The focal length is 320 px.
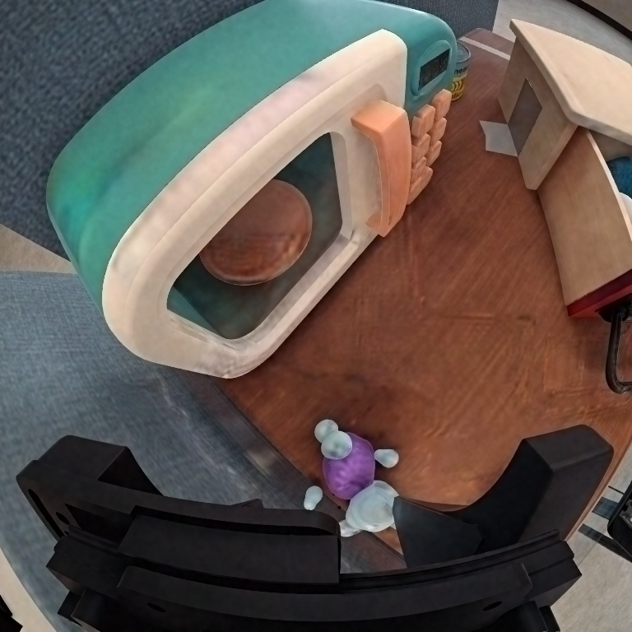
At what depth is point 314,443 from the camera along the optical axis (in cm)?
19.7

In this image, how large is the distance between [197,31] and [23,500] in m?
0.283

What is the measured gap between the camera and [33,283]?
242mm

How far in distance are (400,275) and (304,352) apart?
8.6cm

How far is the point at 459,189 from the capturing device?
0.225 meters

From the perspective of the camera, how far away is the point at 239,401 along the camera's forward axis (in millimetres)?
213

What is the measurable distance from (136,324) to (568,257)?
0.265 metres

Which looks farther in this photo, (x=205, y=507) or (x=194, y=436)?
(x=194, y=436)

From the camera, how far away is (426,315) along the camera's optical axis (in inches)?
8.11

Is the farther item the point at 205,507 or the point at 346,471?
the point at 346,471

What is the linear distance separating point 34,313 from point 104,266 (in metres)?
0.252

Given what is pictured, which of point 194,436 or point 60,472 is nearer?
point 60,472

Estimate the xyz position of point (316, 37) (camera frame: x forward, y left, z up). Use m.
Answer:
(0.088, 0.000, 0.107)

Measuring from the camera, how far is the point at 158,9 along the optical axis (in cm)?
9.2

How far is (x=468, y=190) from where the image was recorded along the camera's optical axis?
223 millimetres

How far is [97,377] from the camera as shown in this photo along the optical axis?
221mm

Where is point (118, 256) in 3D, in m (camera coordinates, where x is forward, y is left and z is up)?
(0.073, 0.053, 0.016)
